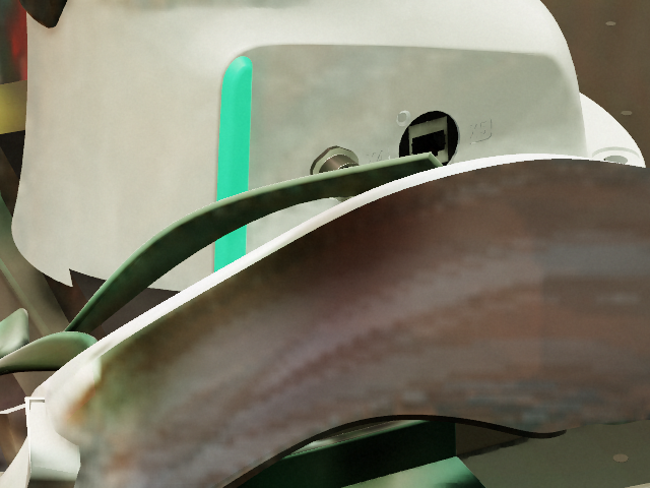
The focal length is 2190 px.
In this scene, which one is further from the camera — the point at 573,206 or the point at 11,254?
the point at 11,254

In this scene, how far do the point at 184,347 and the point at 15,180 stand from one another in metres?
0.377

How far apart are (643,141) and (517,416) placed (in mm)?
435

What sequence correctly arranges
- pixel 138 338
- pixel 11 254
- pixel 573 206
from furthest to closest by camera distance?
pixel 11 254, pixel 573 206, pixel 138 338

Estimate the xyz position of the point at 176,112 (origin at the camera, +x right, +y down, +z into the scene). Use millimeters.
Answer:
(-47, -41, 689)

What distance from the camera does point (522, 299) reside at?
18.80 inches

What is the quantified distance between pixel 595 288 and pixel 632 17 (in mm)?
639

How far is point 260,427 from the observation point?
18.49 inches

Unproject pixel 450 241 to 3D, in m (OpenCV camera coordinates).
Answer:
(0.026, -0.001, 0.452)

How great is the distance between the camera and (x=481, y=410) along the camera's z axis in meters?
0.545

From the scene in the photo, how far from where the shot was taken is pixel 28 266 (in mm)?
786

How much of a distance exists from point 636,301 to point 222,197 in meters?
0.227

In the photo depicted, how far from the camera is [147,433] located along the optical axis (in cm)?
45.0

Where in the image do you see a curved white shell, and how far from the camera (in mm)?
(364, 295), 453 mm

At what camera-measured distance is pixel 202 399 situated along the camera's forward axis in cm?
45.1

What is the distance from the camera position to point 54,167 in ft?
2.383

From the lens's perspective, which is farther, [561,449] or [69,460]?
[561,449]

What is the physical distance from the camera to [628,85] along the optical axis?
3.363 feet
